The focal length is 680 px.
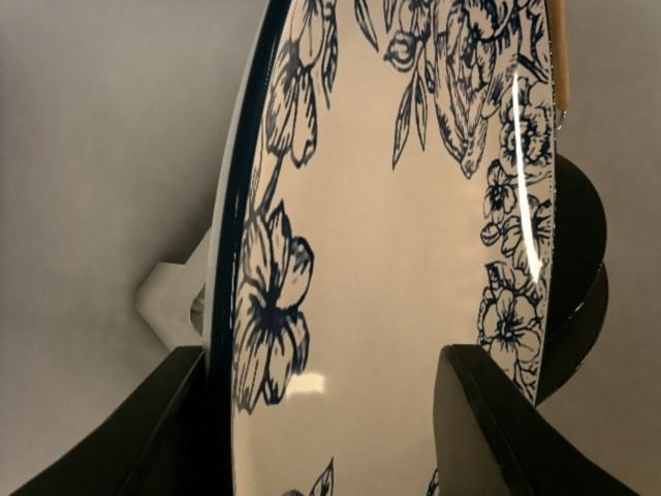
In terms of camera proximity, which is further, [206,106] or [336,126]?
[206,106]

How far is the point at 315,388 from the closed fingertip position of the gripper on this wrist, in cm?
3.8

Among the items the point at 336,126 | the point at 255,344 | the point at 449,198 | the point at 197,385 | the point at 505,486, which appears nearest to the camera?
the point at 505,486

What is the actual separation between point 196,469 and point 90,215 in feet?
1.194

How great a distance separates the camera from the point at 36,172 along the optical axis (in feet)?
1.257

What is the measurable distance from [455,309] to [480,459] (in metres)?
0.148

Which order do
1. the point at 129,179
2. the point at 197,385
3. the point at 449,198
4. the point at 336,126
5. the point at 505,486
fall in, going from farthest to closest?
the point at 129,179 > the point at 449,198 > the point at 336,126 > the point at 197,385 > the point at 505,486

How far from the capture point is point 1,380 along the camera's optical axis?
0.380 m

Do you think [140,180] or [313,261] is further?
[140,180]

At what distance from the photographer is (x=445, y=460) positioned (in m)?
0.092

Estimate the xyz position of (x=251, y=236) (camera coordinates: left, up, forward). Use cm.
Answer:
(1.3, 0.2, 11.2)

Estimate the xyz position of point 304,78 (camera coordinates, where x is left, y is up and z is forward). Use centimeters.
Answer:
(0.5, 3.1, 12.6)

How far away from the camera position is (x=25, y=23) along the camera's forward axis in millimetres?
366

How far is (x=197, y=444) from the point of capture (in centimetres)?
8.5

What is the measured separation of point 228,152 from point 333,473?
0.089m

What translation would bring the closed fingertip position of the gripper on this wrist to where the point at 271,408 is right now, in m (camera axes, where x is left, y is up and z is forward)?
(0.010, -0.001, 0.023)

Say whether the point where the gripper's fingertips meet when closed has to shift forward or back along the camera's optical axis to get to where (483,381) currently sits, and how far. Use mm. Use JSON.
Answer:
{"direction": "back", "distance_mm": 17}

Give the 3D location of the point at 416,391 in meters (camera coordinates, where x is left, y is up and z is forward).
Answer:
(-0.024, -0.040, 0.193)

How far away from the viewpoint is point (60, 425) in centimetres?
42.0

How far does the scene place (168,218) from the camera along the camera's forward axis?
1.581ft

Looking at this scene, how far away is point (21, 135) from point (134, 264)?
11.8cm

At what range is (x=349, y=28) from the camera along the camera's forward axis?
14.2 cm

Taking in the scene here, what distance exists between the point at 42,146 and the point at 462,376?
1.165ft

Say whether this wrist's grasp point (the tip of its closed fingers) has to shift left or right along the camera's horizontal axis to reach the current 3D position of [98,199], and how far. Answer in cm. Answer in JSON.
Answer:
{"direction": "left", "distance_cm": 14.3}

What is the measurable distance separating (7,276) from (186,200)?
0.149m

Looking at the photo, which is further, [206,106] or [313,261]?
[206,106]

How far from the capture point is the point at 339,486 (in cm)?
15.4
